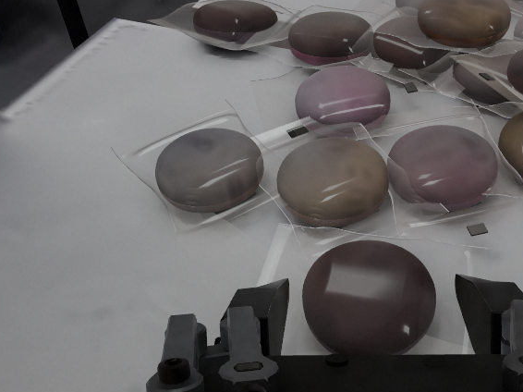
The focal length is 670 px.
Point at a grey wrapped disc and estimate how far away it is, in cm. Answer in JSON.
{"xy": [218, 188], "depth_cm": 26.7}
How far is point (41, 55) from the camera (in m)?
1.743
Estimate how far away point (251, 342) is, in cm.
13.5
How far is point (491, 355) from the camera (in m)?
0.142
